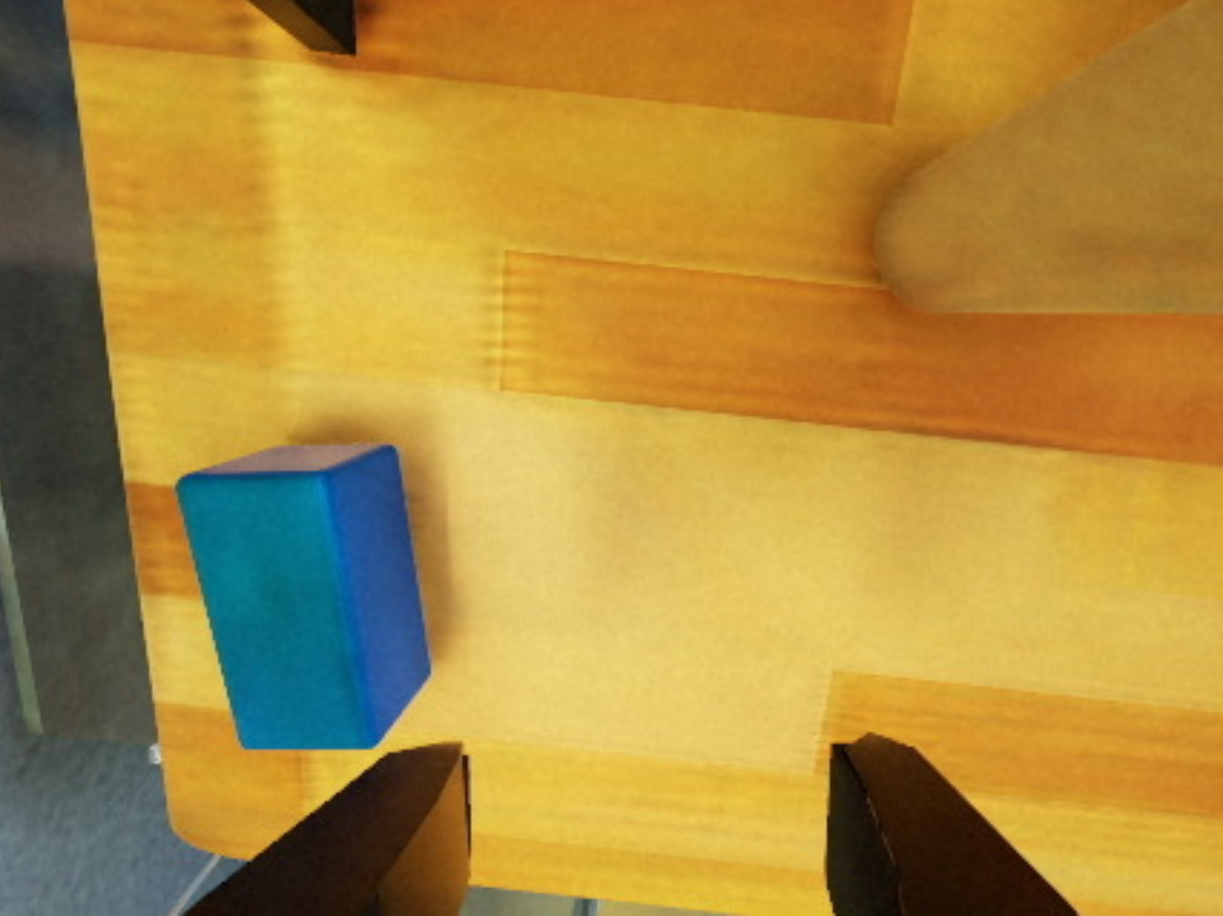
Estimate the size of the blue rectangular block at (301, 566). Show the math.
Physical size ≈ 6.2 cm
Endpoints: (283, 445), (329, 749)
Size in the image = √((329 - 283)² + (749 - 445)²) = 307 px
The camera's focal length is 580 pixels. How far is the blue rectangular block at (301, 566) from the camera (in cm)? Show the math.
Distance from the camera = focal length · physical size / size in the image = 580 · 6.2 / 307 = 11.7 cm
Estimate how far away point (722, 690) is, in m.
0.145
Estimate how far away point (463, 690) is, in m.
0.147
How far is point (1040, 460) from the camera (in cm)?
12.8
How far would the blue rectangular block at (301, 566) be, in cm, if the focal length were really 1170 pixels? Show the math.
Distance from the camera = focal length · physical size / size in the image = 1170 · 6.2 / 307 = 23.6 cm
